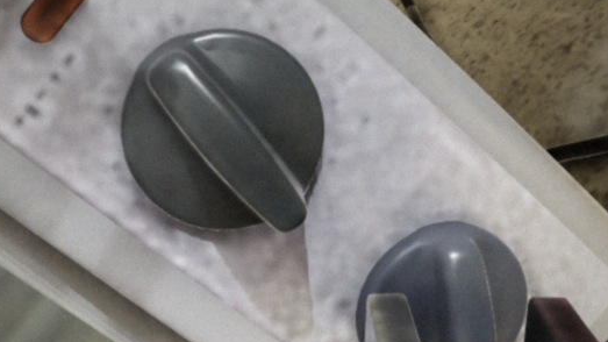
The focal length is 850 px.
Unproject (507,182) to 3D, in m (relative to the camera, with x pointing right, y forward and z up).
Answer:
(0.042, 0.178, -0.002)

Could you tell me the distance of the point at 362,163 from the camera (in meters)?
0.169

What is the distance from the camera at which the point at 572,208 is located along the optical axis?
7.31 inches

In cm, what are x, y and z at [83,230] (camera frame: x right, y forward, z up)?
(-4.3, 16.4, -1.2)

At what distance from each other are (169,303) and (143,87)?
45 mm

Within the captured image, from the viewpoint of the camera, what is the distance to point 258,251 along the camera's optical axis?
17.0cm

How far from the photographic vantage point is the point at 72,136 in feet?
0.518

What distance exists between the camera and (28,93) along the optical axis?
0.155 m

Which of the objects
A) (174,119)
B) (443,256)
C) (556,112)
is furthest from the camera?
(556,112)

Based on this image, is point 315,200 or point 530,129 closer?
point 315,200

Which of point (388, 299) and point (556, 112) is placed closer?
point (388, 299)

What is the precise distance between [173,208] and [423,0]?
0.303 metres

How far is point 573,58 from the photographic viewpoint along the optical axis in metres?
0.326

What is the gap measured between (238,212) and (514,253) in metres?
0.063

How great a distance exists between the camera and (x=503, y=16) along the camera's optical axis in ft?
1.233

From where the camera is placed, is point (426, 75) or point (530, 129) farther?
point (530, 129)

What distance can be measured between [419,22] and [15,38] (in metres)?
0.290

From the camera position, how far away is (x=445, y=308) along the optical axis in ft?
0.554

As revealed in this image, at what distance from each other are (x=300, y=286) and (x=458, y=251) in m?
0.033

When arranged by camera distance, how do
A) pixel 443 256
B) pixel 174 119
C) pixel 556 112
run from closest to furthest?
pixel 174 119 < pixel 443 256 < pixel 556 112

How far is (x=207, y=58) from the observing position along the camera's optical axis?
154mm

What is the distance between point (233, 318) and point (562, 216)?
74mm

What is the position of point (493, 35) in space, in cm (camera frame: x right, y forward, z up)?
(8.3, 37.4, 6.0)
